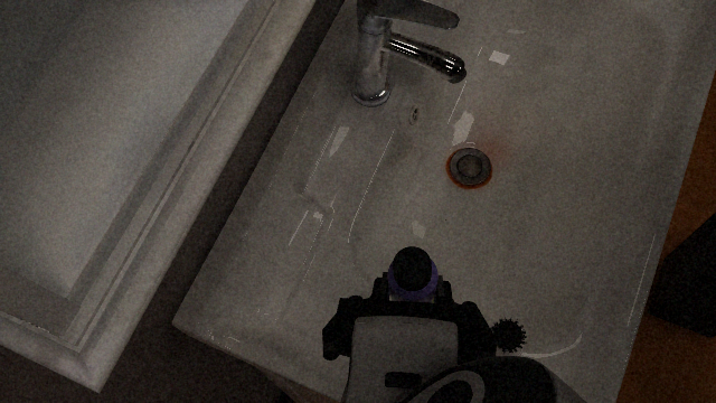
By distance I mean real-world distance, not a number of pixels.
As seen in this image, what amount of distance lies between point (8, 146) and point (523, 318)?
645 mm

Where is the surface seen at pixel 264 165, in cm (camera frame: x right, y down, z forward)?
(-11.3, -4.4, 84.2)

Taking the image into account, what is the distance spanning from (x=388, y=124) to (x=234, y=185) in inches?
9.21

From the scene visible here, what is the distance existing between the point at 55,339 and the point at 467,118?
2.586ft

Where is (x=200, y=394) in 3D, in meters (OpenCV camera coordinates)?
(-0.225, 0.276, 0.995)

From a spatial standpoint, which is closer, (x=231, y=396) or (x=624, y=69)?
(x=624, y=69)

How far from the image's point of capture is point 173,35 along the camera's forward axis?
16.71 inches

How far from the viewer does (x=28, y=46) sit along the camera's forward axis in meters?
0.403

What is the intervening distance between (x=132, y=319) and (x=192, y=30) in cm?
17.6

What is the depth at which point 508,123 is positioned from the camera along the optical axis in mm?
1057

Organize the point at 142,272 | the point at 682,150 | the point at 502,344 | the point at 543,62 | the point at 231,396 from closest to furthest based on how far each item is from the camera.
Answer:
the point at 142,272, the point at 502,344, the point at 682,150, the point at 543,62, the point at 231,396

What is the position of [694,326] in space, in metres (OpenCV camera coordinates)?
(0.730, 0.271, 1.511)

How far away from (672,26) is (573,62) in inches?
5.64

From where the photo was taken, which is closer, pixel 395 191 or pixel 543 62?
pixel 395 191

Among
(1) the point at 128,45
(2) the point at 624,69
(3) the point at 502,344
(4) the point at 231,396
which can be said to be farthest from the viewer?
(4) the point at 231,396

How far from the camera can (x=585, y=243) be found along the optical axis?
881 mm

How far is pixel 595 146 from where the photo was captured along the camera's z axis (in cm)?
96.9

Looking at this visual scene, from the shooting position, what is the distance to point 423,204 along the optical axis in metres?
1.010

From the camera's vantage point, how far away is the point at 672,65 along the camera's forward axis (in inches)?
36.83

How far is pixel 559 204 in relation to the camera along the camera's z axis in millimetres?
959

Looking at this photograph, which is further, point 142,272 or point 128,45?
point 128,45

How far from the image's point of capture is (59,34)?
1.388ft

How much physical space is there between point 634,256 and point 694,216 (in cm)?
94.8
